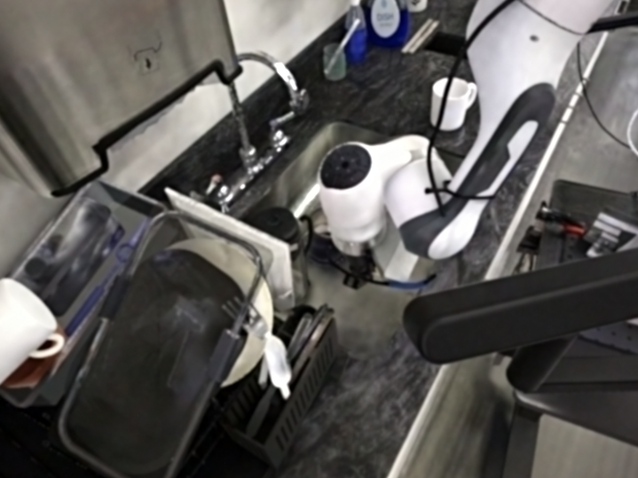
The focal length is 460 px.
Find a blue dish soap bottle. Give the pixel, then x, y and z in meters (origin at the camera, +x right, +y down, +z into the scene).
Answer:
(389, 31), at (0.196, -0.574, 1.289)

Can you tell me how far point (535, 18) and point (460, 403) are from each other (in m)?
1.285

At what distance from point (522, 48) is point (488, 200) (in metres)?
0.176

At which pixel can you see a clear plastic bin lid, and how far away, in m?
[180, 355], 0.551 m

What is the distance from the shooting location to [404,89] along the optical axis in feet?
3.941

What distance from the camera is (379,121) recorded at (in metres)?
1.126

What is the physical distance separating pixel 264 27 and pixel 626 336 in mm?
936

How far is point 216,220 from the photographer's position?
0.700m

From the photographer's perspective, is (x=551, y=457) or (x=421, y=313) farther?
(x=551, y=457)

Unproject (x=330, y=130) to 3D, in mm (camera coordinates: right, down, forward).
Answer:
(29, -269, 1160)

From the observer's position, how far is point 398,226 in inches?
24.35

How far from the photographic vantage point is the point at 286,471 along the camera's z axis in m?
0.646

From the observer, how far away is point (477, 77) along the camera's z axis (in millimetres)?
500

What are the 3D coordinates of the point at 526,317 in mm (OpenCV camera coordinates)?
(113, 43, 251)

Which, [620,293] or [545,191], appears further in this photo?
[545,191]

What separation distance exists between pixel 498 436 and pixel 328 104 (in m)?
1.096

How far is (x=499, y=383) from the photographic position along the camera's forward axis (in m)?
1.500

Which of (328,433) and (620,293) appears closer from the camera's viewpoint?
(620,293)

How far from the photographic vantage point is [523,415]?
1331mm

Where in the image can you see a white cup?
(24, 326)
